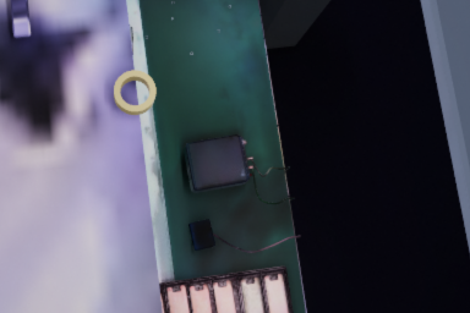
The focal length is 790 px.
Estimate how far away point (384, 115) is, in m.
2.698
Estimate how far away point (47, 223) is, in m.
1.385
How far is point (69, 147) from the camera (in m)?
1.413
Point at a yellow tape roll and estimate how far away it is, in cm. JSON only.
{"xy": [127, 76], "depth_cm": 140.6}
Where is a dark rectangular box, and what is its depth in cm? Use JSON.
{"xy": [224, 152], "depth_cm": 181.5}
